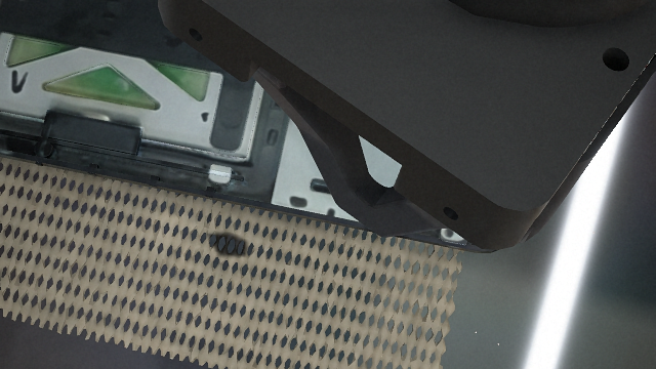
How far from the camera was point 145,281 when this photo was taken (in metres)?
0.387

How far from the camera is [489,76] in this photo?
167 millimetres

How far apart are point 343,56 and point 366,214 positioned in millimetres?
97

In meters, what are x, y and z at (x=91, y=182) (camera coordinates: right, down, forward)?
(-0.077, -0.001, 0.395)

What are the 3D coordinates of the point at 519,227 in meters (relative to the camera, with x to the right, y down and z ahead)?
(0.026, 0.006, 0.163)

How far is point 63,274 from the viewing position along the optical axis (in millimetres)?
389

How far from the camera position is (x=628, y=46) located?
0.568 ft

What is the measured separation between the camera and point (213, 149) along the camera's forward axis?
38.9cm

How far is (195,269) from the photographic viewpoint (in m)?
0.387

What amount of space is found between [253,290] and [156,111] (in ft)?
0.219

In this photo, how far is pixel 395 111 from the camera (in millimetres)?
162

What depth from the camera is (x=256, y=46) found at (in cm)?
16.6

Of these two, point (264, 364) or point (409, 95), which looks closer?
point (409, 95)

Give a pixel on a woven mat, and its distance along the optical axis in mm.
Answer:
[287, 245], 387 mm

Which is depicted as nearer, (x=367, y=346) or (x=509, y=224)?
(x=509, y=224)

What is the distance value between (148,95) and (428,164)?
9.66 inches

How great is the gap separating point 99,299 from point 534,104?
0.247m

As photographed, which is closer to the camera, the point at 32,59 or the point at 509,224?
the point at 509,224
